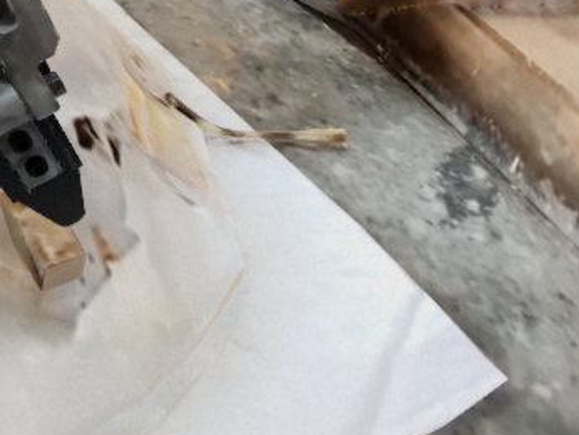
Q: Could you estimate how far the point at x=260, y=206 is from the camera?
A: That's 16.2 in.
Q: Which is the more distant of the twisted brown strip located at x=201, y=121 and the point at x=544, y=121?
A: It's the point at x=544, y=121.
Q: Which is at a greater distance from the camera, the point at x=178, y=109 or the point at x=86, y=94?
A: The point at x=178, y=109.
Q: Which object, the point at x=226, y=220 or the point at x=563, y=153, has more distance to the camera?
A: The point at x=563, y=153, it's more distant.
